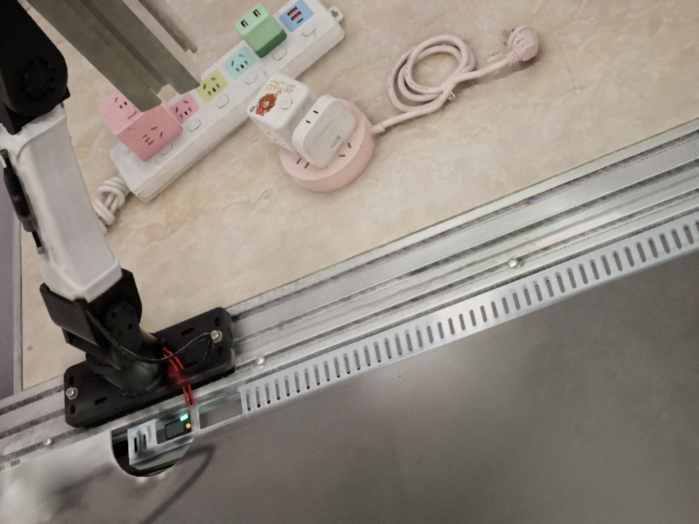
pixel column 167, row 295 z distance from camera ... 1.30 meters.
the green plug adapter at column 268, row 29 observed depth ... 1.33 meters.
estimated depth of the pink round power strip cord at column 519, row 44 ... 1.20 meters.
